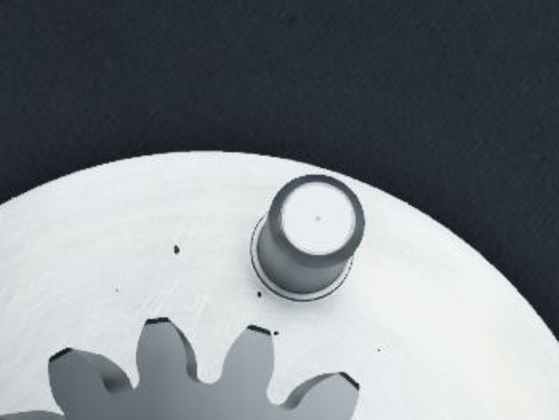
From the camera, how far is point x=454, y=228 (cm)? Roughly is fine.
20 cm
depth from camera for point x=527, y=53
I need it in cm. Roughly is fine.
21 cm
From where this photo was taken, how far away is point x=338, y=90 (cm)? Roughly is fine.
20 cm
How far does point x=538, y=173 lie from the point of view of this shot (cm)? Roughly is fine.
20 cm
How far from point x=287, y=7 is point x=538, y=173 (cm)? Roughly is fine.
5 cm
what is distance of point x=527, y=74 to the camera
I need it in cm. Roughly is fine.
21 cm
In this picture, how far from the camera is point x=165, y=262 (cm)? Roughly is fine.
19 cm
From the camera, how far is point x=287, y=7 (cm)? Roughly is fine.
21 cm
